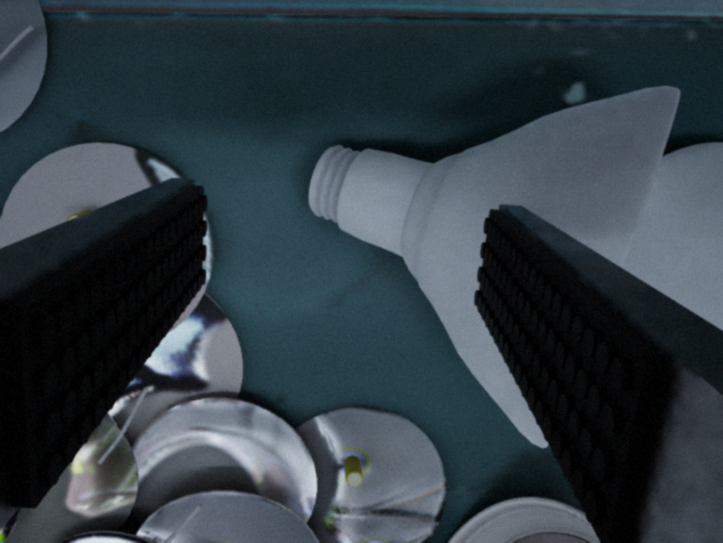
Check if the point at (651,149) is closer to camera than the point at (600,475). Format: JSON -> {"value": false}
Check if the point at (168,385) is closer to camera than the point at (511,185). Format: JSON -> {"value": false}
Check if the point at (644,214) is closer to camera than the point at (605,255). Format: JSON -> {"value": false}
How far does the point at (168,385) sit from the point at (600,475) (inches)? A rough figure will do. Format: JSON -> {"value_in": 9}
